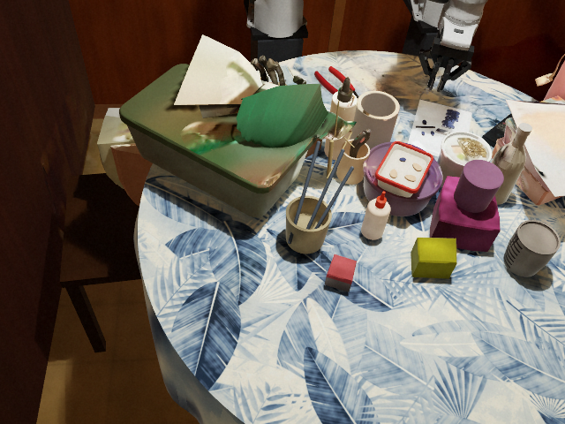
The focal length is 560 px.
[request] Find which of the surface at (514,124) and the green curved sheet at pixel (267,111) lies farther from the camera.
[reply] The surface at (514,124)
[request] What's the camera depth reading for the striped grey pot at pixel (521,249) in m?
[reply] 1.14 m
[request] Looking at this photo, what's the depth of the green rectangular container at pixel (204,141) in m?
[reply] 1.18 m
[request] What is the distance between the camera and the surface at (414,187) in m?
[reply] 1.21 m
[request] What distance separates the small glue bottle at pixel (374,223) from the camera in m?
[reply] 1.19 m
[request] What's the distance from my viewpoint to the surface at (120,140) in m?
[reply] 1.48 m
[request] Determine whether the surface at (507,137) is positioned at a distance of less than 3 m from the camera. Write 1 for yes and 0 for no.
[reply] 1
